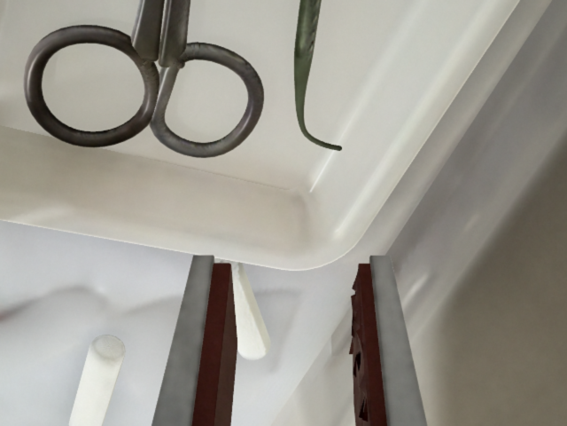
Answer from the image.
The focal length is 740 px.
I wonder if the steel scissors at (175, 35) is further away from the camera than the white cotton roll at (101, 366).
no
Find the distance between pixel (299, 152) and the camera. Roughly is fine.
17 centimetres
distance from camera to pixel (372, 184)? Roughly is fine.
17 centimetres
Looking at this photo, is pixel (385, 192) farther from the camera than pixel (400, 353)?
yes
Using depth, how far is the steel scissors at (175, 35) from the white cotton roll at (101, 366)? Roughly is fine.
10 centimetres
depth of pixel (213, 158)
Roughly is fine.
17 centimetres
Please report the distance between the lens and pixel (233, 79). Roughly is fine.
16 centimetres
